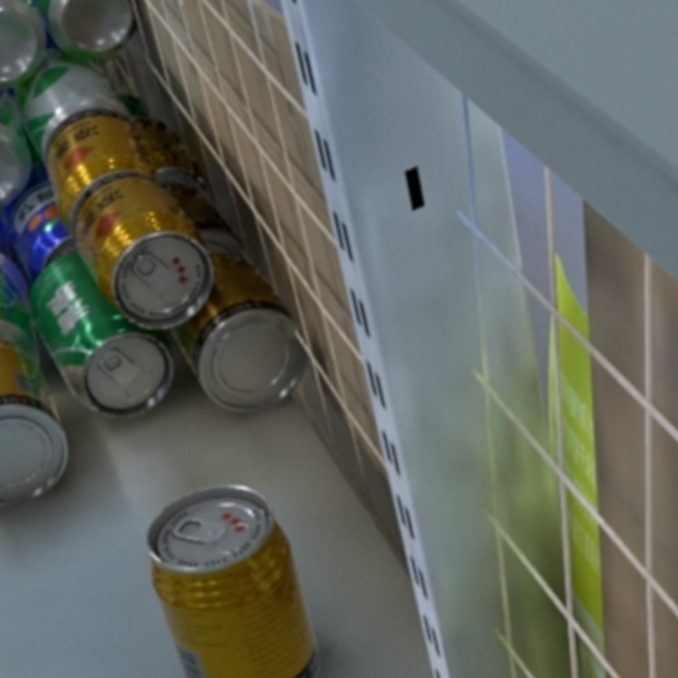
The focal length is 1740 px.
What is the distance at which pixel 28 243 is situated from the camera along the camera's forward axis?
1129 millimetres

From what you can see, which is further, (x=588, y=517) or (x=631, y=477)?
(x=588, y=517)

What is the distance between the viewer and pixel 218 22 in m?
0.951

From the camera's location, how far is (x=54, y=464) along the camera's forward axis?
0.976 meters

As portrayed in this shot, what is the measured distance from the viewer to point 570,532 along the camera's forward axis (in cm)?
71.6

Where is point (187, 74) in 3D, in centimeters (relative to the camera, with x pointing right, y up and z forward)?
(-9.6, 16.6, 110.8)

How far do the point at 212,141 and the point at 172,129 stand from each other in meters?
0.156

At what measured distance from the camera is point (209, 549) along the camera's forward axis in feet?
2.525

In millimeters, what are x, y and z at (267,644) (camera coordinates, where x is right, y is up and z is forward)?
(-32, -138, 778)

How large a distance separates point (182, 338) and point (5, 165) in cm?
22.8

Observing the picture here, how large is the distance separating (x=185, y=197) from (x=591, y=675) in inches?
18.82

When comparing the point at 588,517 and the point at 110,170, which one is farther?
the point at 110,170

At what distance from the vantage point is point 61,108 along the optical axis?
1.135 m

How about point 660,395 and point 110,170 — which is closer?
point 660,395

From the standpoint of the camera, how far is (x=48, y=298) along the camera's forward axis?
3.455 feet

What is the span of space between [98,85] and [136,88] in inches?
9.58

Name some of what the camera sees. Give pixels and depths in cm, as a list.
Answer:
- gold can (25,435): 96.2 cm

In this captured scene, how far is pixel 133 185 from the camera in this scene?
1.016 metres
